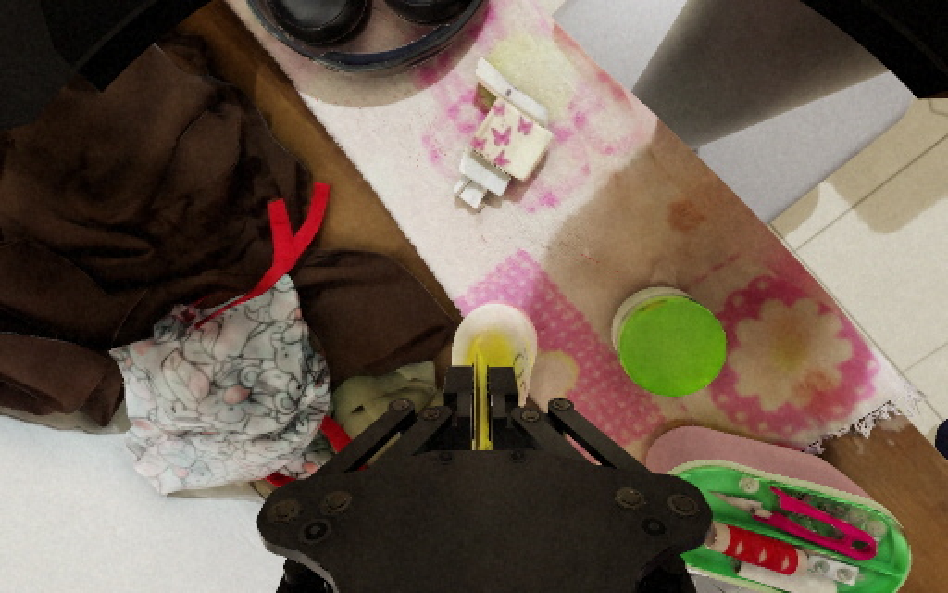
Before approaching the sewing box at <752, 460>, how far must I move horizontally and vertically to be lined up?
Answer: Shift 17.9 centimeters to the right and 13.1 centimeters down.
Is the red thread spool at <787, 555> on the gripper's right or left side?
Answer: Going by the photo, right.
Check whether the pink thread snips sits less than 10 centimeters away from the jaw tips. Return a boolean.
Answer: False
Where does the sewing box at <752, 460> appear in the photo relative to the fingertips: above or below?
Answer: The sewing box at <752, 460> appears below the fingertips in the photo.
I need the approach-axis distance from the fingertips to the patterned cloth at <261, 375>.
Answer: 16.7 centimeters from the fingertips.
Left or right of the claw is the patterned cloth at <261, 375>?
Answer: Left, that's it.
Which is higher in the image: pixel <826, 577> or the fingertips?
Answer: In the image, the fingertips appear higher than pixel <826, 577>.
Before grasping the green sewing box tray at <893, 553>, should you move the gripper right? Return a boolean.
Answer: True
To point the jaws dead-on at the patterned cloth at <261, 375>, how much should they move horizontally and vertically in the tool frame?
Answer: To line the gripper up with the patterned cloth at <261, 375> in its own frame, it should move 15.5 centimeters to the left and 9.8 centimeters down.
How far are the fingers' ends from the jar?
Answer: About 20.0 centimeters from the jar.
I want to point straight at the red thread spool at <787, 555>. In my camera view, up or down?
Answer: Down, toward the red thread spool at <787, 555>.
